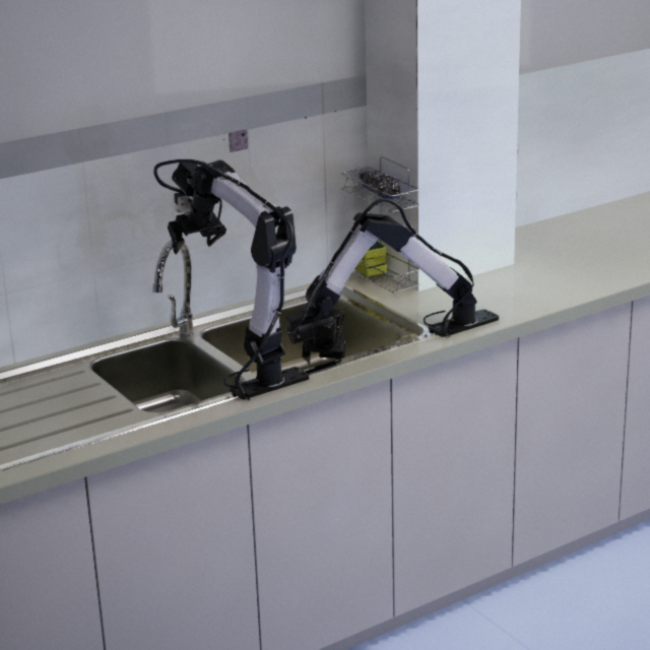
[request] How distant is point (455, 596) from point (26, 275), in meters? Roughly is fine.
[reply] 1.6
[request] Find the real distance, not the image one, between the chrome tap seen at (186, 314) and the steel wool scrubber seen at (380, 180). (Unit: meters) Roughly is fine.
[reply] 0.7
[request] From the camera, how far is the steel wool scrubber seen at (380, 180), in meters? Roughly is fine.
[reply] 3.9
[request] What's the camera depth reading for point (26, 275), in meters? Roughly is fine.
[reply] 3.6
